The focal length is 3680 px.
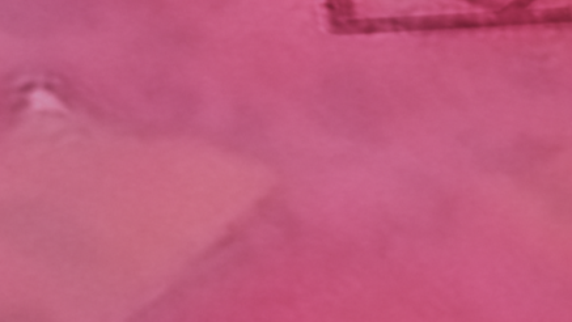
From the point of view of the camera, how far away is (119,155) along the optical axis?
764mm

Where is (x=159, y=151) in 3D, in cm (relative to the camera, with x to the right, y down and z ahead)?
(-2.6, -0.2, 76.6)

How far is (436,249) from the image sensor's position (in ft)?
2.455

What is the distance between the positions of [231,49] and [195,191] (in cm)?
5.0

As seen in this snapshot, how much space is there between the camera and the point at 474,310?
73.4 centimetres

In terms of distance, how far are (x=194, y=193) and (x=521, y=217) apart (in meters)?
0.068

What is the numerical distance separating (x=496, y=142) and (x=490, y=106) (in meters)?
0.012

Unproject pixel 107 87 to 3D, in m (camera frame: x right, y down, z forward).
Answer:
(-0.038, -0.016, 0.782)

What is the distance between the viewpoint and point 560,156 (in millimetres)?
775

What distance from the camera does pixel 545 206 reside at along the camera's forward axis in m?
0.762

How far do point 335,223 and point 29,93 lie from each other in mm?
74

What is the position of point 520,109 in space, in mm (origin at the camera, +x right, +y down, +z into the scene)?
(50, -11, 787)

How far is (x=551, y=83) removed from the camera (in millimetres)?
795

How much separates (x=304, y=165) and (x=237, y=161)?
14mm

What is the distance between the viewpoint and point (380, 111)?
2.567ft

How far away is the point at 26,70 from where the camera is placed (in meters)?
0.784

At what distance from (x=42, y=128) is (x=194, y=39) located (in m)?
0.046

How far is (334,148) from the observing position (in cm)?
77.1
